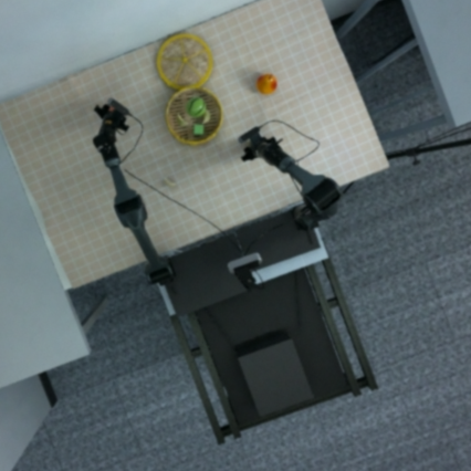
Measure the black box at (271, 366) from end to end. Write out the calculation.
Real size ≈ 27.0 cm
Endpoints: (262, 341), (286, 407)
Size in the image = √((286 − 262)² + (407 − 341)²) = 70 px
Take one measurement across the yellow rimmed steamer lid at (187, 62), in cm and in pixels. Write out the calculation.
Real size ≈ 21.6 cm
Endpoints: (157, 62), (212, 62)
Size in the image = 212 − 157 = 55 px
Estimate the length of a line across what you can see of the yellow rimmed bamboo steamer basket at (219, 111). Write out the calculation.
Real size ≈ 23.3 cm
Endpoints: (194, 86), (194, 145)
Size in the image = 145 − 86 = 59 px
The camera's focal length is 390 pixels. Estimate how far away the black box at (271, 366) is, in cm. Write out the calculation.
Distance = focal length × real size / size in the image = 390 × 27.0 / 70 = 150.4 cm
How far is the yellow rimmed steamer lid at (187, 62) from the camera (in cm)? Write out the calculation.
Distance = focal length × real size / size in the image = 390 × 21.6 / 55 = 153.2 cm
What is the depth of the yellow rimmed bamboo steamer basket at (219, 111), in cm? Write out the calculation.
Distance = focal length × real size / size in the image = 390 × 23.3 / 59 = 154.0 cm
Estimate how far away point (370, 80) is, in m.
2.256
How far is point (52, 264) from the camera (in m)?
1.583
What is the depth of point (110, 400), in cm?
236.2
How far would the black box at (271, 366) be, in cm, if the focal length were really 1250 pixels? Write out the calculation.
Distance = focal length × real size / size in the image = 1250 × 27.0 / 70 = 482.1 cm
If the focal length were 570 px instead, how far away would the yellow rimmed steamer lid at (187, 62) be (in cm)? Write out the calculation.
Distance = focal length × real size / size in the image = 570 × 21.6 / 55 = 223.9 cm
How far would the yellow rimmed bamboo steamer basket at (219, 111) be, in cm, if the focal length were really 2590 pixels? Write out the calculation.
Distance = focal length × real size / size in the image = 2590 × 23.3 / 59 = 1022.8 cm
